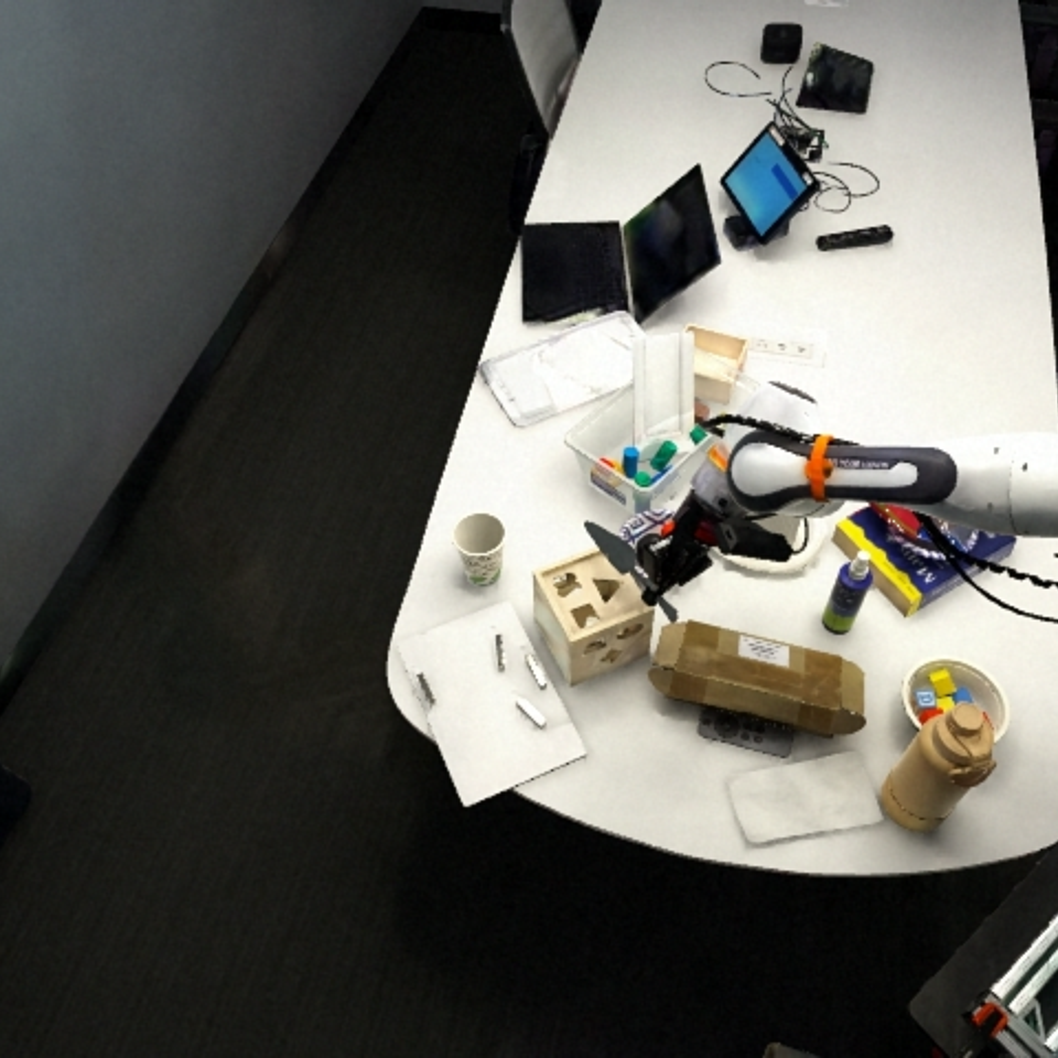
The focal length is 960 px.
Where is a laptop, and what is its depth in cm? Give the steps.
Pixel: (563, 283)
Edges: (520, 274), (625, 270)
Size in the image = sqrt((625 - 520)**2 + (274 - 270)**2) = 105 px
Real size ~ 23.2 cm
Depth = focal length * real size / size in the image = 960 * 23.2 / 105 = 212.1 cm
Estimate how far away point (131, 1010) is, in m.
1.962
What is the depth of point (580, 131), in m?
2.481
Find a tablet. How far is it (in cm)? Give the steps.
Pixel: (765, 184)
Edges: (725, 237), (798, 154)
Size in the image = sqrt((798 - 725)**2 + (237 - 154)**2) = 111 px
Real size ~ 22.9 cm
Depth = focal length * real size / size in the image = 960 * 22.9 / 111 = 198.1 cm
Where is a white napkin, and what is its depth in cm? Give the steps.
Pixel: (785, 796)
Edges: (736, 811), (870, 785)
Size in the image = sqrt((870 - 736)**2 + (811 - 785)**2) = 136 px
Real size ~ 20.3 cm
Depth = focal length * real size / size in the image = 960 * 20.3 / 136 = 143.3 cm
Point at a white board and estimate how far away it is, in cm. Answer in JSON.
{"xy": [474, 759], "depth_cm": 144.6}
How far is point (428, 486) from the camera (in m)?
2.782
